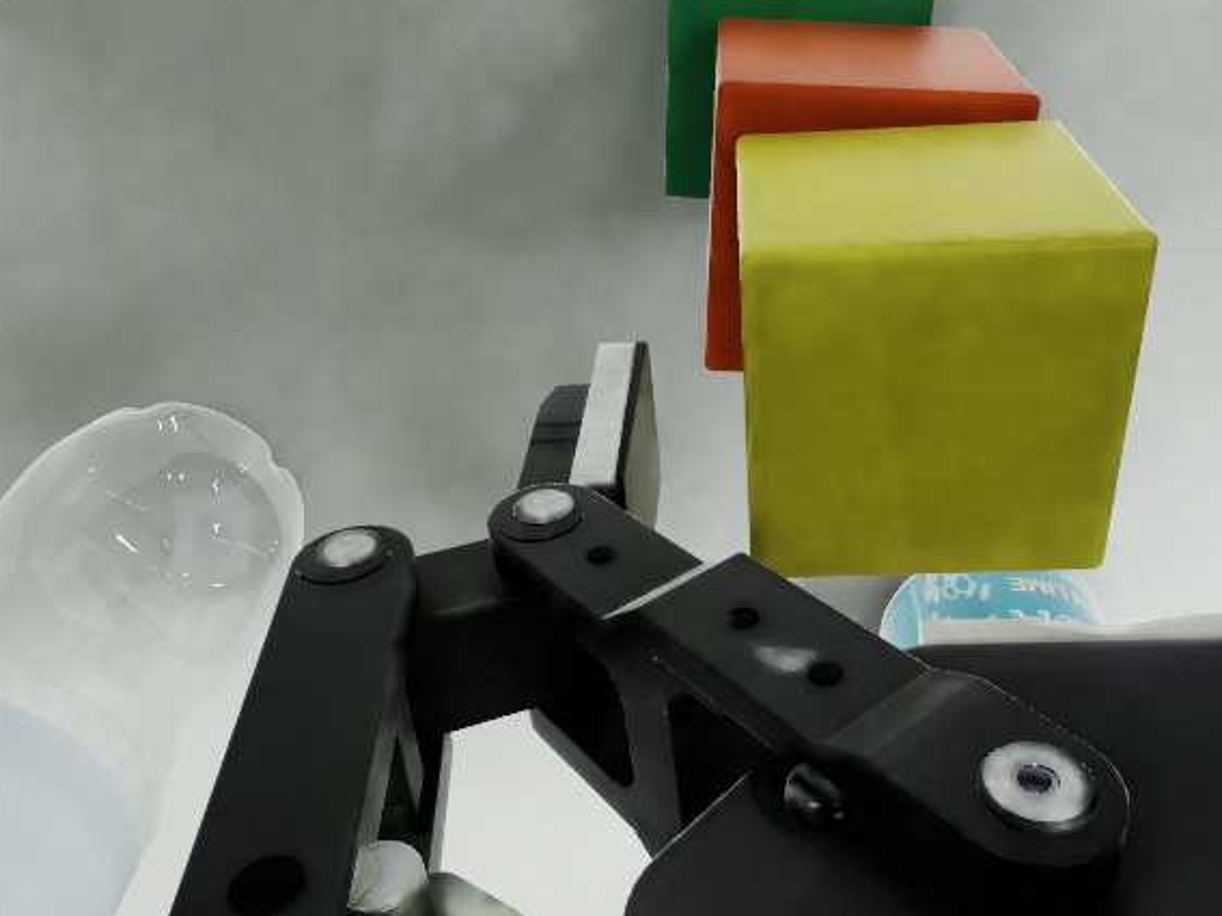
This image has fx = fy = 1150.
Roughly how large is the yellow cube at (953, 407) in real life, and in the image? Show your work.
Actual size ≈ 6.6 cm
Edge pixels: (945, 125), (959, 573)
Apparent size = √((959 - 945)² + (573 - 125)²) = 448 px
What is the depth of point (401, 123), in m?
0.28
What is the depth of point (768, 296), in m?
0.14
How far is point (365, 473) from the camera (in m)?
0.33
